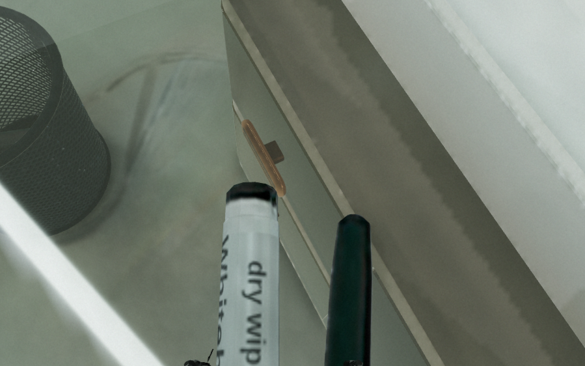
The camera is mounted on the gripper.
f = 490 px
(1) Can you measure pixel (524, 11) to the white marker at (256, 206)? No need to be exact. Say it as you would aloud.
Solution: Seven centimetres
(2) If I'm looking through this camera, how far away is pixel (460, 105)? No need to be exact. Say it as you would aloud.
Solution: Seven centimetres
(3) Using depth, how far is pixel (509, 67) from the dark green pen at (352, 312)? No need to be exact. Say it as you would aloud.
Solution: Six centimetres
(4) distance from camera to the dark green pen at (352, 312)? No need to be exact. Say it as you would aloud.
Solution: Eleven centimetres
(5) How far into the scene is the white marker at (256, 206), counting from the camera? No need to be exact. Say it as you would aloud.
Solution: Twelve centimetres
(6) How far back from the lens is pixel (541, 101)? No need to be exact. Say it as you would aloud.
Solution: Eight centimetres
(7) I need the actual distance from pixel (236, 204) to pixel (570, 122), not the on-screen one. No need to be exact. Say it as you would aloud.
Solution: Seven centimetres
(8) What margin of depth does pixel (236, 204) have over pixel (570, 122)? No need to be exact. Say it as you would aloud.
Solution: Four centimetres
